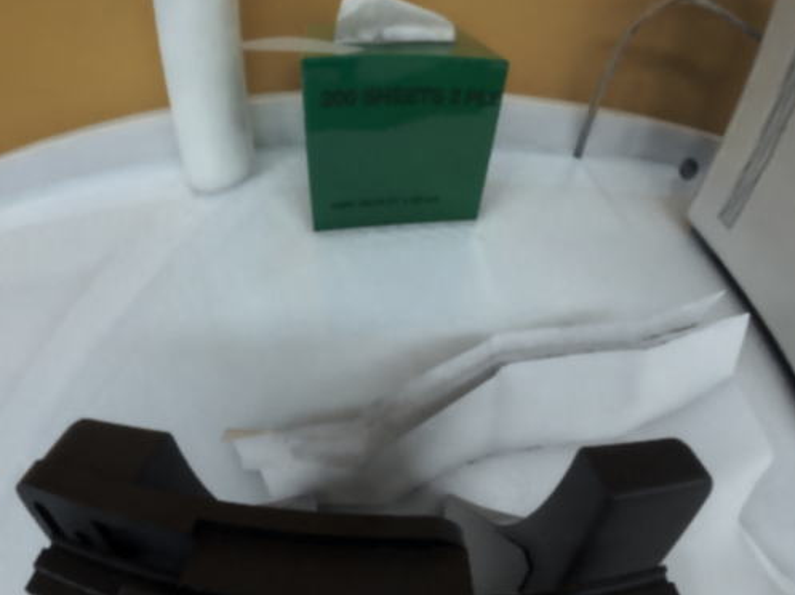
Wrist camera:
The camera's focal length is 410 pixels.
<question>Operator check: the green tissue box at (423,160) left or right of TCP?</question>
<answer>Right</answer>
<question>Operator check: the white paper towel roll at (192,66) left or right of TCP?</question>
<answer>Left</answer>
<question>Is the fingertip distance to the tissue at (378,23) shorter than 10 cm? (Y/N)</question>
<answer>N</answer>
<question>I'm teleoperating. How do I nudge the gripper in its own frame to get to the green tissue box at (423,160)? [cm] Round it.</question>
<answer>2 cm to the right, 11 cm up and 15 cm forward</answer>
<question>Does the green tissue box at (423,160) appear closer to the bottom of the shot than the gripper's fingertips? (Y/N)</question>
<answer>N</answer>
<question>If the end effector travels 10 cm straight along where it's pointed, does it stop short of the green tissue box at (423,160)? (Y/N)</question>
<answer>Y</answer>
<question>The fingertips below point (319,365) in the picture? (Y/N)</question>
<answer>Y</answer>
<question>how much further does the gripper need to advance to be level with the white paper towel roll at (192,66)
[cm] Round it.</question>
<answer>16 cm</answer>
